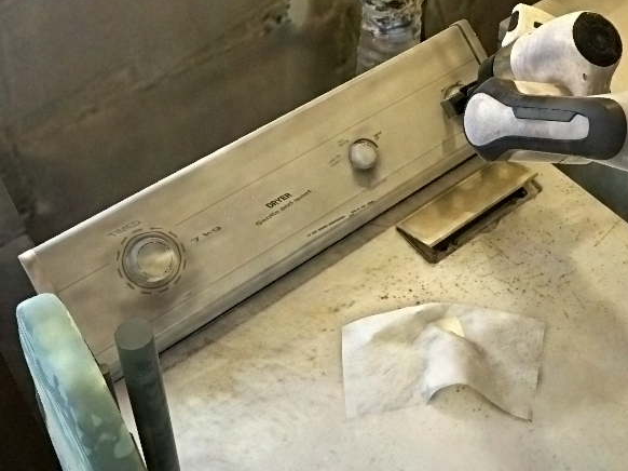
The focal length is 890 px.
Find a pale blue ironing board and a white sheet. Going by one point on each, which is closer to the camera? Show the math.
Pale blue ironing board: pixel (82, 384), depth ≈ 55.4 cm
White sheet: pixel (502, 350), depth ≈ 116.3 cm
Comparison: 55.4 < 116.3
Closer: pale blue ironing board
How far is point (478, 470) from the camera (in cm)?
105.7
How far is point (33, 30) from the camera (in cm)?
123.6
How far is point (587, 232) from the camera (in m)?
1.304
